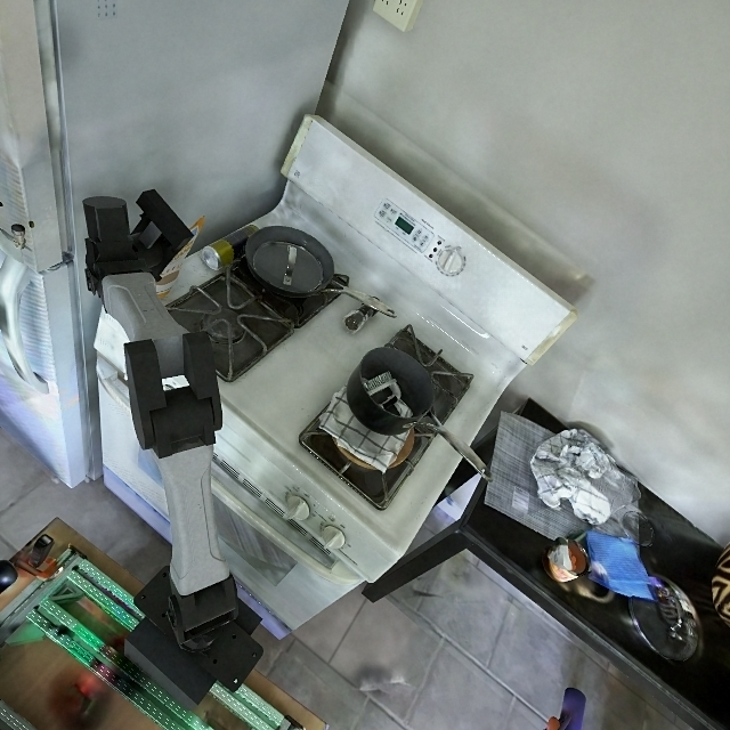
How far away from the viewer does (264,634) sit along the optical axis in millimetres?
1625

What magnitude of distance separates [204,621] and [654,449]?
128.7 centimetres

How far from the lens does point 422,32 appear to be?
45.57 inches

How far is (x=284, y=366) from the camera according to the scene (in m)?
1.104

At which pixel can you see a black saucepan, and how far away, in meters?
(418, 382), 1.085 meters

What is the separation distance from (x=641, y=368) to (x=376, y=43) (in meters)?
1.032

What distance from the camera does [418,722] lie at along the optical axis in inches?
64.59

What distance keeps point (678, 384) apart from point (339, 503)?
0.931m

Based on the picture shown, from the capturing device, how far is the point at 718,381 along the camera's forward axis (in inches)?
49.52

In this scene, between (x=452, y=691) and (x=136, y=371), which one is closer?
(x=136, y=371)

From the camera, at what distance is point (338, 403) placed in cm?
102.4

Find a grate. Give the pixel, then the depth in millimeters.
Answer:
(414, 339), 1243 millimeters

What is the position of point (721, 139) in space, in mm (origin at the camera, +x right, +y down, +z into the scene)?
(679, -429, 993)

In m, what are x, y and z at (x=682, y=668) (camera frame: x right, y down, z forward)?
(0.751, 0.719, 1.232)

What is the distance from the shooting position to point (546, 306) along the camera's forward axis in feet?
3.717

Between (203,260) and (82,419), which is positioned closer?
(203,260)

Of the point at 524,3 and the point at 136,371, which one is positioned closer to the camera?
the point at 136,371

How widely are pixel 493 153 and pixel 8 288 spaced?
1.042 metres

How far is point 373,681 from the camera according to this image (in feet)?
5.451
